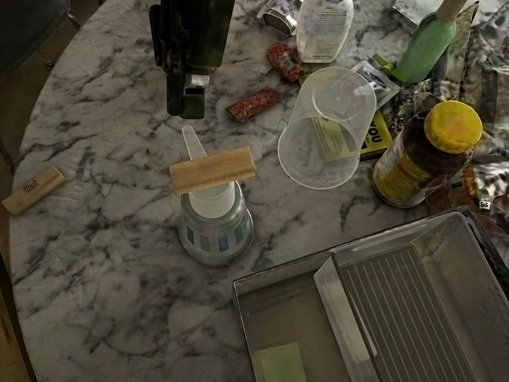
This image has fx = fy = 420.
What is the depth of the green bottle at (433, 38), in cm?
57.6
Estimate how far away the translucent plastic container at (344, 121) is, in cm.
49.1
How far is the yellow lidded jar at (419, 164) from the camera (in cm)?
49.1
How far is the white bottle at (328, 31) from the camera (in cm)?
59.0
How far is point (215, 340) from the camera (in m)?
0.50
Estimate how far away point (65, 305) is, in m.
0.50
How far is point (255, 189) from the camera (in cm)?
56.8
